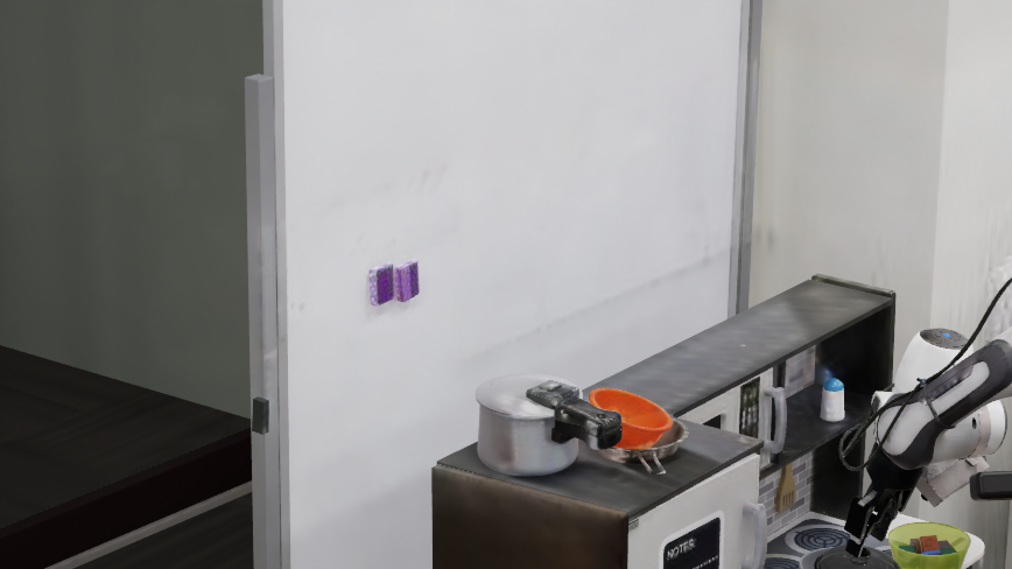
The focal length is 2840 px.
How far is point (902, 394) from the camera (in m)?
3.64
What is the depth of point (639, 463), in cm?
350.6
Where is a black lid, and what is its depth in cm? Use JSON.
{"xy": [840, 564], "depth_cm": 392.9}
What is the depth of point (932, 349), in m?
3.71
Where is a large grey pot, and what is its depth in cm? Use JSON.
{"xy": [528, 440], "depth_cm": 344.3}
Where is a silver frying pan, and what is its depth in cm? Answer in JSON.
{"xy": [631, 457], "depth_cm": 349.7}
